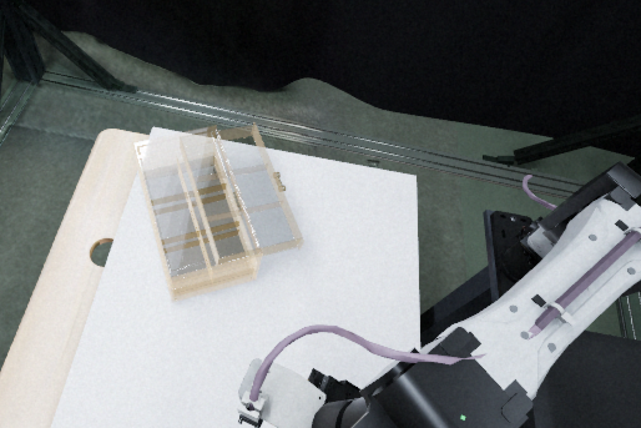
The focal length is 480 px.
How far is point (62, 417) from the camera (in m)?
0.626
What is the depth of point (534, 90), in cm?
161.7
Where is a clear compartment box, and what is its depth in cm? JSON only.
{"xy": [235, 215], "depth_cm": 68.2}
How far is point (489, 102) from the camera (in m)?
1.670
